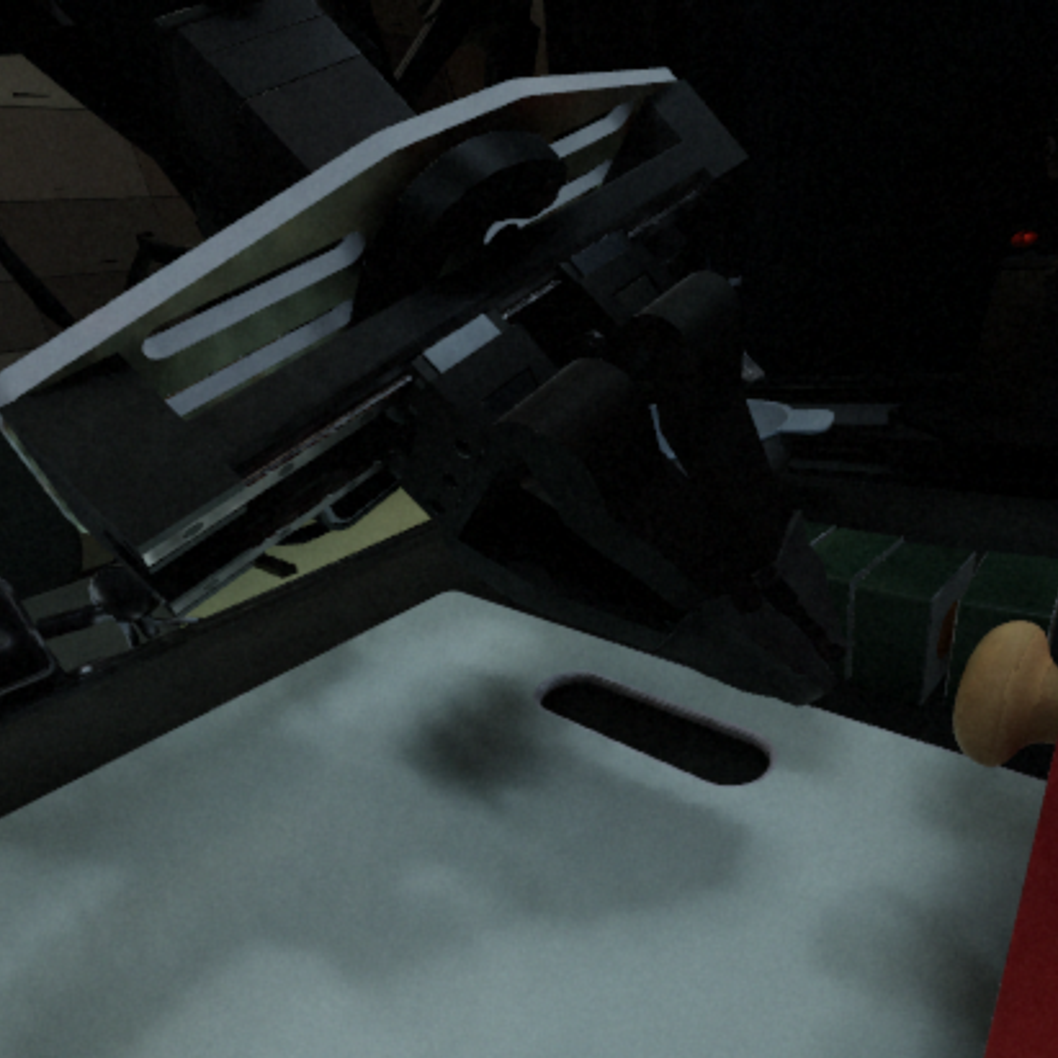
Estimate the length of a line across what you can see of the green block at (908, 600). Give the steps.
Physical size ≈ 5.0 cm
Edge pixels: (883, 696), (923, 543)
Apparent size = √((923 - 883)² + (696 - 543)²) = 158 px
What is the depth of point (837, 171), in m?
0.51
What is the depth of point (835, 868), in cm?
14.1
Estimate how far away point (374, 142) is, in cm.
9.1
